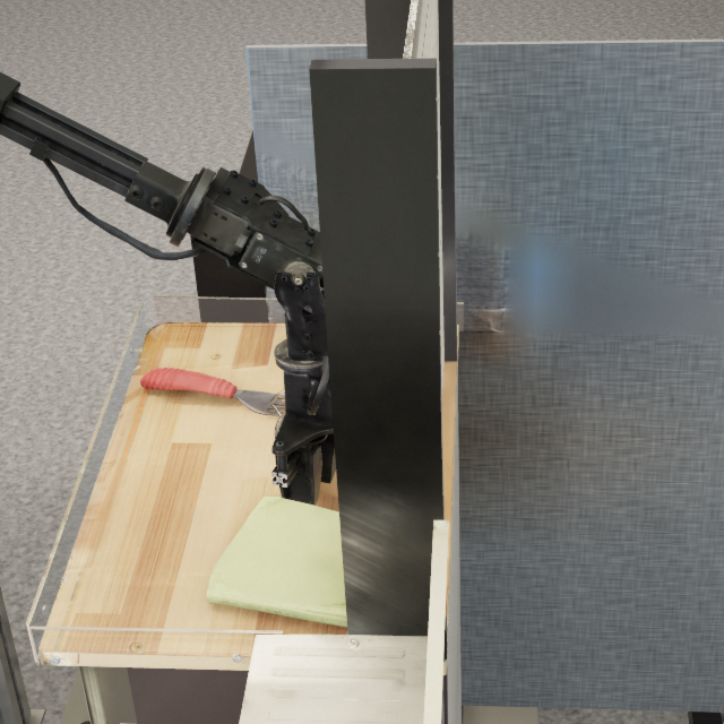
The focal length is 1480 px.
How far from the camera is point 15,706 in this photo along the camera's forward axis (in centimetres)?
140.3

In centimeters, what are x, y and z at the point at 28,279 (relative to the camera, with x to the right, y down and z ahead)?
(-52.6, -12.9, 233.1)

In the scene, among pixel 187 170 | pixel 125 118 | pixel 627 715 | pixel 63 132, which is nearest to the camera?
pixel 63 132

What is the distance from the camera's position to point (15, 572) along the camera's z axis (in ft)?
5.750

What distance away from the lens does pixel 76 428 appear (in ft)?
6.535

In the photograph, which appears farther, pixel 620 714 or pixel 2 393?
pixel 2 393

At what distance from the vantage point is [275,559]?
3.176ft

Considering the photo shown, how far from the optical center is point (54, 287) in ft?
7.568

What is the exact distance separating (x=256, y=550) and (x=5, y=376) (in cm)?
121.6

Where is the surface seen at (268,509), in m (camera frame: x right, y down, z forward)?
(-0.064, 0.101, 1.011)

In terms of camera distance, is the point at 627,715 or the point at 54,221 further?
the point at 54,221

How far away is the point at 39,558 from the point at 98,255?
29.11 inches

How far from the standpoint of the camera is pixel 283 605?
3.060ft

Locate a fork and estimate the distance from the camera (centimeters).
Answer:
(173, 381), 114.0 centimeters

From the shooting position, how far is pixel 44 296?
2285 mm

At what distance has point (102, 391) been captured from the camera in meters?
2.061

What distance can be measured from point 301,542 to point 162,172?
26.8 centimetres

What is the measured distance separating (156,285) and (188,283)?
0.162 ft
